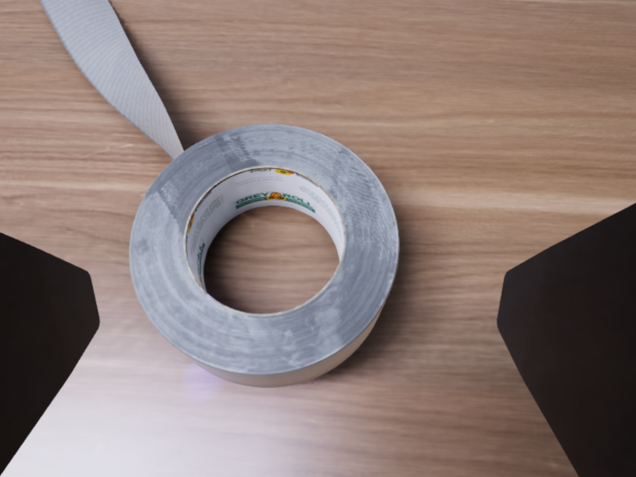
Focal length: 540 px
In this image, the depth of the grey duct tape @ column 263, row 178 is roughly 294 millimetres.
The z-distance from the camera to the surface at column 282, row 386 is 286 millimetres.
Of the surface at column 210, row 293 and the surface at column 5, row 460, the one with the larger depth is the surface at column 210, row 293.
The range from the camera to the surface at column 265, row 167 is 282 millimetres.
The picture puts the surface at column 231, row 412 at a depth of 284 millimetres.
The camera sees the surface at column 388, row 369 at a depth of 292 millimetres.
